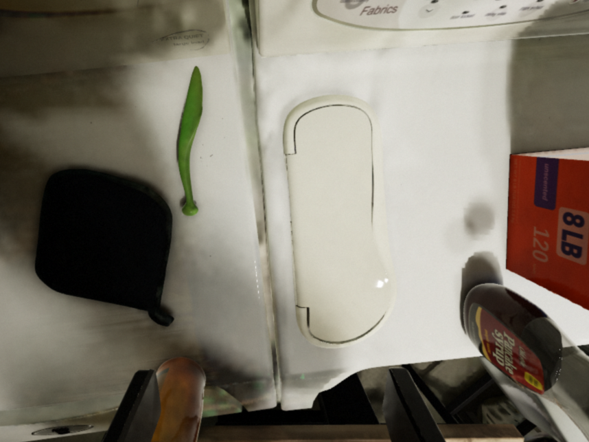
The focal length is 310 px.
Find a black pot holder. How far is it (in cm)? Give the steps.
Position in the image: (94, 225)
Edge pixels: (39, 219), (168, 260)
Apparent size = √((168 − 39)² + (260 − 219)²) = 135 px
Real size ≈ 15.8 cm
Depth = focal length × real size ÷ apparent size = 310 × 15.8 ÷ 135 = 36.3 cm
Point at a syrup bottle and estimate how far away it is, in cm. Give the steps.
Position in the image: (529, 339)
Edge pixels: (529, 391), (571, 339)
Apparent size = √((571 − 529)² + (391 − 339)²) = 67 px
Real size ≈ 7.4 cm
Depth = focal length × real size ÷ apparent size = 310 × 7.4 ÷ 67 = 34.2 cm
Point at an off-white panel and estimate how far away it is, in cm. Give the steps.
Position in the image: (328, 273)
Edge pixels: (320, 108), (349, 339)
Apparent size = √((349 − 320)² + (339 − 108)²) = 233 px
Real size ≈ 30.0 cm
Depth = focal length × real size ÷ apparent size = 310 × 30.0 ÷ 233 = 39.9 cm
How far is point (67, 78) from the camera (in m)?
0.356
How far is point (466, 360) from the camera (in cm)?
147.7
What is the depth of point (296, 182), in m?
0.376
